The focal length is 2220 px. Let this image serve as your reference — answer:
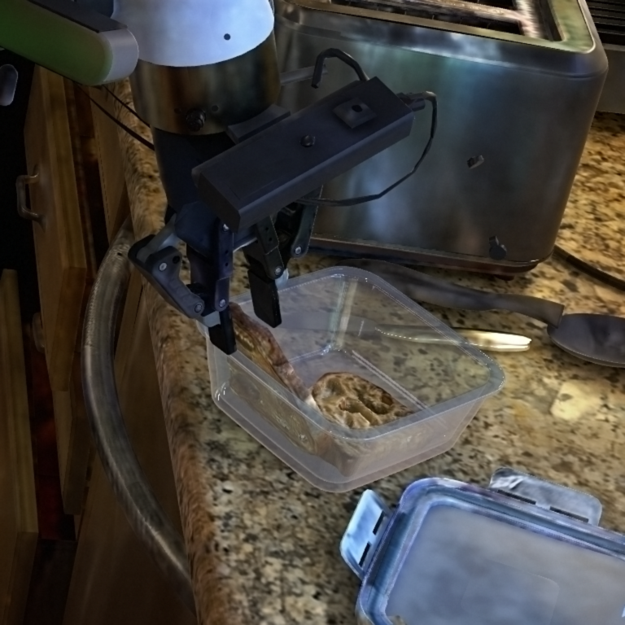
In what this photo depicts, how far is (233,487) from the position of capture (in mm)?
1407

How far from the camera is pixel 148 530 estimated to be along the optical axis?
151.5cm

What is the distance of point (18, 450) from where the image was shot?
88.50 inches

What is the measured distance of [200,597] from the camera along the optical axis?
52.22 inches

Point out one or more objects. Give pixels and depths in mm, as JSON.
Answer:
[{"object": "dark serving spoon", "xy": [605, 344], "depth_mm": 1643}, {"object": "power cord", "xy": [613, 282], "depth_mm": 1725}]

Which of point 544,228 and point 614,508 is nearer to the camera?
point 614,508

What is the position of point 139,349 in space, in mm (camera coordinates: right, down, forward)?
(-149, 32, 1915)

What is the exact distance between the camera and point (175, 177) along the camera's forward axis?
4.292 ft

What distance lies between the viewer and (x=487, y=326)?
163.9 centimetres

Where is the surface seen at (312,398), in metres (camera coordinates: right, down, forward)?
(0.000, 0.054, 1.408)

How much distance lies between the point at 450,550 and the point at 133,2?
0.406 m

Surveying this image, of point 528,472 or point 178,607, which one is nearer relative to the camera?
point 528,472

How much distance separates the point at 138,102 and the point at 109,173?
745 mm

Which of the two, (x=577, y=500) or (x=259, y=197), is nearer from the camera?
(x=259, y=197)

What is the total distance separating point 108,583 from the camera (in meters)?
1.936

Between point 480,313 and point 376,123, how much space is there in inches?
16.07

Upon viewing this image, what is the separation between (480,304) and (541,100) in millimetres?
156

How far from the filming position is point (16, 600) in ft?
7.182
